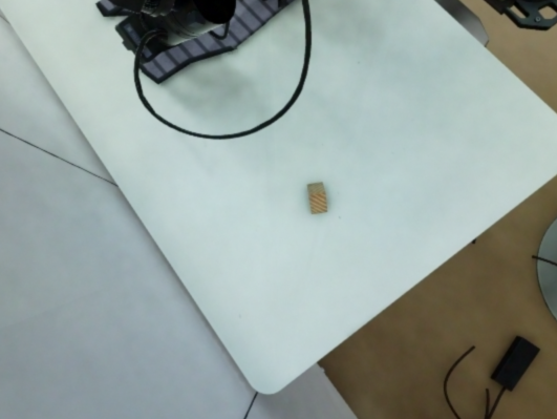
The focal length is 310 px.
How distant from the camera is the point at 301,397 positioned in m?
0.630

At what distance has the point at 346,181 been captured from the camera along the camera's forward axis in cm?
47.2

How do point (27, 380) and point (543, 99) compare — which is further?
point (543, 99)

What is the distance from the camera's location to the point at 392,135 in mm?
479

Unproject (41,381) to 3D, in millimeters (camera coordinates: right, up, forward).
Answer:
(-141, -103, 182)

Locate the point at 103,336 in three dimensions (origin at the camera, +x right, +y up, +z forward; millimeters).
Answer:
(-144, -105, 253)

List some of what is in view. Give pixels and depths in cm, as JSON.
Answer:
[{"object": "wooden building block", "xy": [319, 196], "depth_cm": 44.9}, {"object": "power brick", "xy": [520, 352], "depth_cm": 101.6}]

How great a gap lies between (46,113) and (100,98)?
3.91 inches

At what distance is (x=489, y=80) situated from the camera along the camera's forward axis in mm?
482

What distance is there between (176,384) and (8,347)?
156 millimetres

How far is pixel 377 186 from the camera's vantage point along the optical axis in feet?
1.526

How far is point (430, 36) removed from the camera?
50.9cm

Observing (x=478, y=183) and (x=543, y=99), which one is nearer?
(x=478, y=183)

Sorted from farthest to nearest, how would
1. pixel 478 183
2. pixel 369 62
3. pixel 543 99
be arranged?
pixel 543 99 > pixel 369 62 > pixel 478 183

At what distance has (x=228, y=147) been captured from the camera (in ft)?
1.657

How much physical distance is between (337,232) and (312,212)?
4.7cm

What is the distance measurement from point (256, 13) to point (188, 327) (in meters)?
0.514

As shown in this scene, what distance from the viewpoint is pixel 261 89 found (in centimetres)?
52.1
